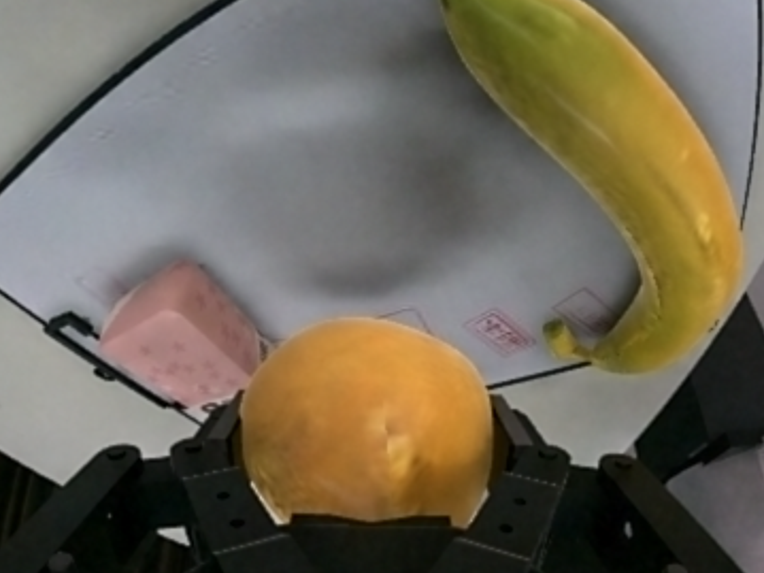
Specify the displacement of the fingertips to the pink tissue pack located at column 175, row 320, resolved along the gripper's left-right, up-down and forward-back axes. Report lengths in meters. Looks like 0.067 m left, 0.030 m up and 0.011 m forward.
